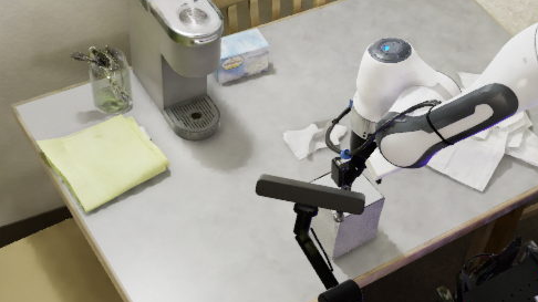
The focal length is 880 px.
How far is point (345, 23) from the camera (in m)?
2.257
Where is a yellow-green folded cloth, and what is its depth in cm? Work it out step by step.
Position in the image: (95, 166)
Endpoints: (60, 177), (146, 131)
Size in the image = sqrt((146 - 60)^2 + (177 - 131)^2) = 98 px
Physical size: about 20.0 cm
Depth = focal length * physical size / size in the image = 880 * 20.0 / 98 = 179.6 cm
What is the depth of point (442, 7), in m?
2.364
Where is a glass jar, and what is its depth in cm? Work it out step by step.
Position in the image: (117, 81)
Endpoints: (90, 83), (130, 79)
Size in the image = sqrt((130 - 90)^2 + (83 - 79)^2) = 40 px
Physical size: about 8.2 cm
Depth = focal length * physical size / size in the image = 880 * 8.2 / 40 = 180.4 cm
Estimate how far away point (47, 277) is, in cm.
199.4
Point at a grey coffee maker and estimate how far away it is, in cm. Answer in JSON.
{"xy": [177, 11], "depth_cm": 173.2}
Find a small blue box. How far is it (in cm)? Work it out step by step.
Position in the image: (249, 44)
Endpoints: (233, 34), (245, 76)
Size in the image = sqrt((245 - 233)^2 + (76 - 34)^2) = 44 px
Physical size: about 10.2 cm
Depth = focal length * physical size / size in the image = 880 * 10.2 / 44 = 204.0 cm
